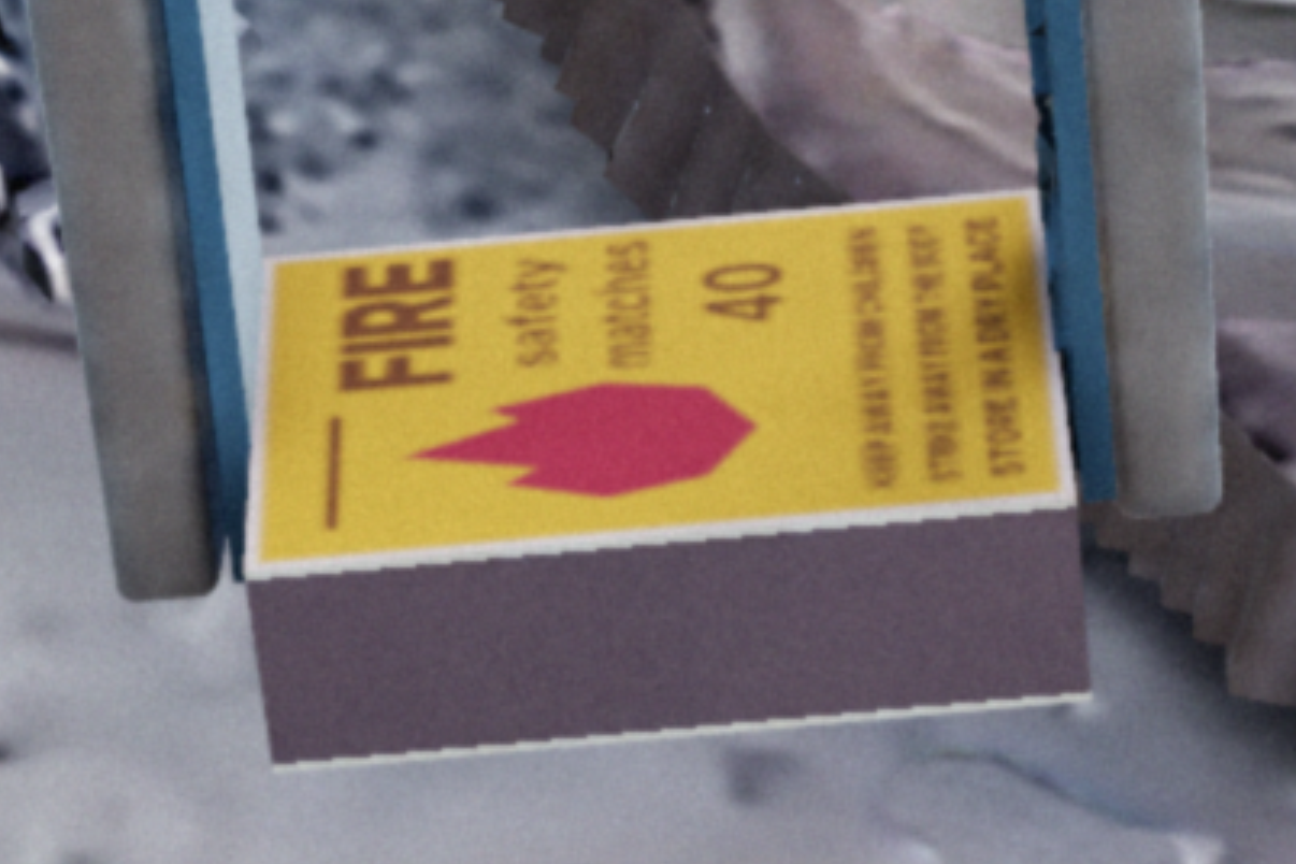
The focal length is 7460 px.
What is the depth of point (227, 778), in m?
0.729
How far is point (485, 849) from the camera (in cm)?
71.9
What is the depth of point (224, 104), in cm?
44.1
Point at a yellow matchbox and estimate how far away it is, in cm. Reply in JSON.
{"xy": [849, 520], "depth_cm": 42.8}
